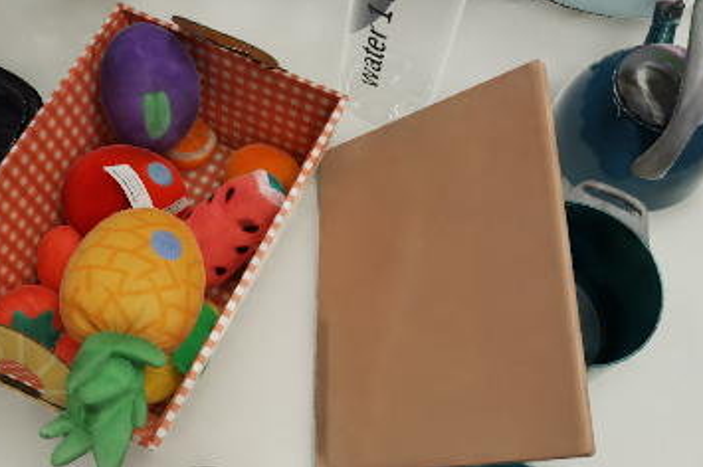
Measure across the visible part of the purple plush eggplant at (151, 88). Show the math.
Actual size ≈ 6.7 cm
Endpoints: (100, 88), (199, 88)
Apparent size = 199 - 100 = 99 px
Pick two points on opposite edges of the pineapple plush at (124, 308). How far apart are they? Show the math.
Actual size ≈ 16.4 cm
Endpoints: (62, 466), (165, 207)
Apparent size = √((165 - 62)² + (466 - 207)²) = 279 px
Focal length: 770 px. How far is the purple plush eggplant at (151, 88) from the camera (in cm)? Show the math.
Depth = focal length × actual size / apparent size = 770 × 6.7 / 99 = 52.1 cm
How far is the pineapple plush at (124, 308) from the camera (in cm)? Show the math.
Depth = focal length × actual size / apparent size = 770 × 16.4 / 279 = 45.3 cm
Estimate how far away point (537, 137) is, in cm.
47.3
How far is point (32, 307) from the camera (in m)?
0.503
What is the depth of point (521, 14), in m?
0.656
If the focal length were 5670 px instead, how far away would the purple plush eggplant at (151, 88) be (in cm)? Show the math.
Depth = focal length × actual size / apparent size = 5670 × 6.7 / 99 = 383.7 cm
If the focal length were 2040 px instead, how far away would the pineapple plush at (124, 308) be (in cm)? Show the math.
Depth = focal length × actual size / apparent size = 2040 × 16.4 / 279 = 119.9 cm
